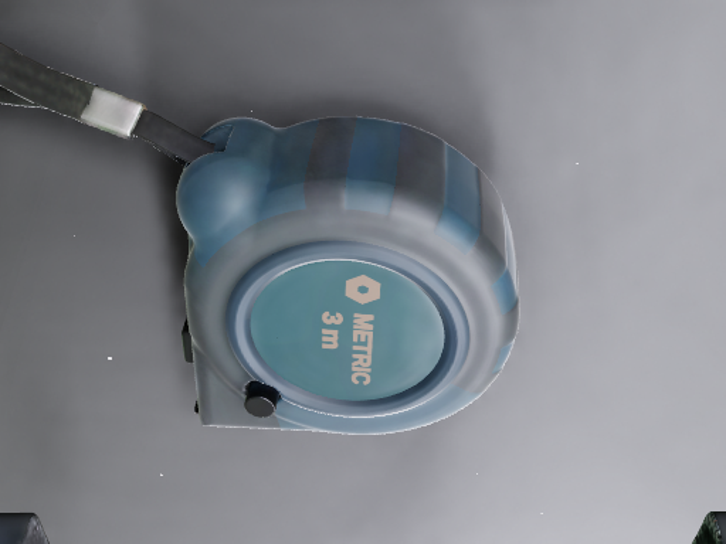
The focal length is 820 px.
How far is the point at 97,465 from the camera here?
220 millimetres

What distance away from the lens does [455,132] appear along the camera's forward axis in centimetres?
15.4

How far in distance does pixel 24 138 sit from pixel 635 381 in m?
0.15

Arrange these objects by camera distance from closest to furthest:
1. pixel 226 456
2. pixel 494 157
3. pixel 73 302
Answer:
1. pixel 494 157
2. pixel 73 302
3. pixel 226 456

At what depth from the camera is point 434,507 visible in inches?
9.13

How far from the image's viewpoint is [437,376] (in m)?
0.15

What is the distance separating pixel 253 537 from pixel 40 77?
0.16m

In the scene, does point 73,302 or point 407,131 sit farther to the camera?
point 73,302

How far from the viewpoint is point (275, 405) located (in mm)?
151

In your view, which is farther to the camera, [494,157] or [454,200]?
[494,157]

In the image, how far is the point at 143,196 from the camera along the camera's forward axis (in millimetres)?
164

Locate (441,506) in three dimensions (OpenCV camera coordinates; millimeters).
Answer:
(22, 66, 232)

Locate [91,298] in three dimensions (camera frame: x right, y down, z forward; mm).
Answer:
(-60, 6, 181)

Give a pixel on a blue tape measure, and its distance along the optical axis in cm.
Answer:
[326, 292], 13.7 cm

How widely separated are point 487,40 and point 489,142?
21 mm

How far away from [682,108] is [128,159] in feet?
0.34

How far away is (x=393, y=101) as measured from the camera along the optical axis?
0.15 meters

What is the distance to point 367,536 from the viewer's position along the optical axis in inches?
9.50
